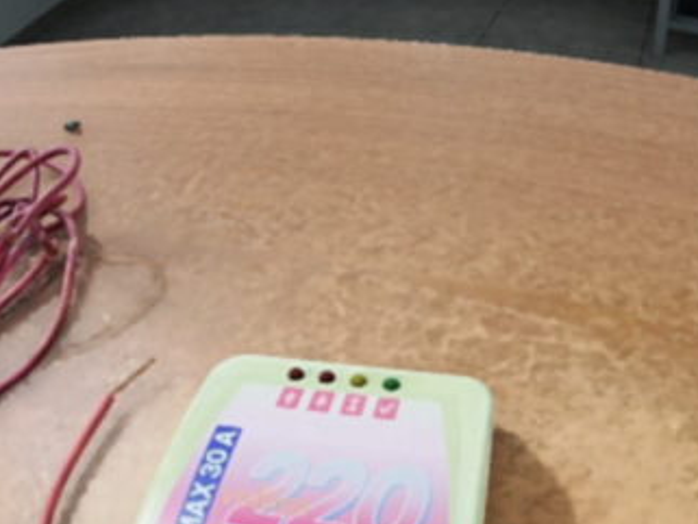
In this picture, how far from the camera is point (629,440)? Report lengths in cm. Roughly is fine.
18 cm from the camera.
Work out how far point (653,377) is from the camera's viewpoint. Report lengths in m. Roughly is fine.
About 0.19 m from the camera.
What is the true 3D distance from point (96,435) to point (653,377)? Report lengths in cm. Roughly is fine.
I'd say 17 cm.
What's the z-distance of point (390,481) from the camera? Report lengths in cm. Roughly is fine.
14 cm or so.
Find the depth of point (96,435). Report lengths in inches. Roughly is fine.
The depth is 8 in.
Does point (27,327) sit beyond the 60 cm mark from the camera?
no
